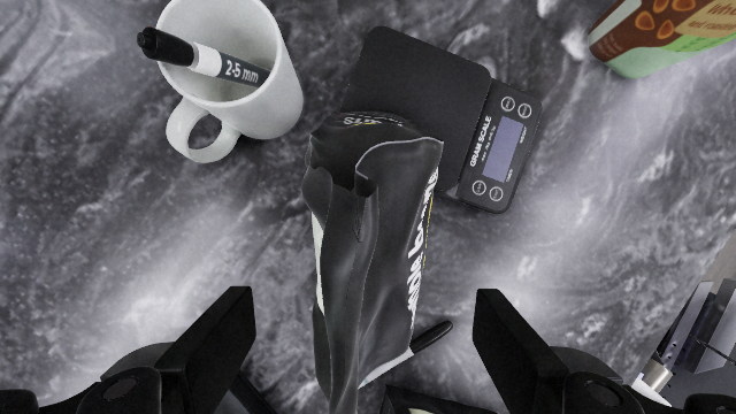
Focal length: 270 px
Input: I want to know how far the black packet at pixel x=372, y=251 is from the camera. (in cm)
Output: Roughly 5.8 cm.
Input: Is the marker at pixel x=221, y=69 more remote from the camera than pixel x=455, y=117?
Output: No.
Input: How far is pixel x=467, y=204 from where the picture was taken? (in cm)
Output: Roughly 28.0 cm.
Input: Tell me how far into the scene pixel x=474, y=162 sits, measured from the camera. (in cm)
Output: Roughly 27.8 cm.
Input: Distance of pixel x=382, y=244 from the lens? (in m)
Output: Roughly 0.115 m.
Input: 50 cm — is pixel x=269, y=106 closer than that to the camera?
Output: Yes.
